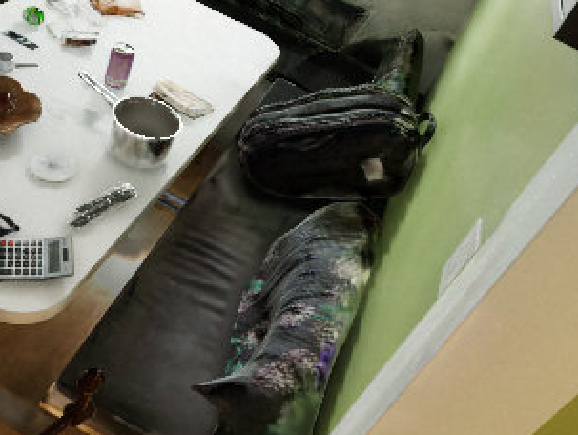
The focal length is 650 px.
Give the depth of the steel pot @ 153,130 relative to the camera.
About 1.70 m from the camera.
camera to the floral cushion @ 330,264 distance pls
Maybe 1.63 m.
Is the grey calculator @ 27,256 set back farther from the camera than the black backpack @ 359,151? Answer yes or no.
No.
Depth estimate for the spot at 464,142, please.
Somewhere near 1.49 m.
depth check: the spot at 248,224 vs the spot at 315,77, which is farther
The spot at 315,77 lies farther out.
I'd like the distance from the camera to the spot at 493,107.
Looks like 1.38 m.
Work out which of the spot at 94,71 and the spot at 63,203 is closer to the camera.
It's the spot at 63,203.
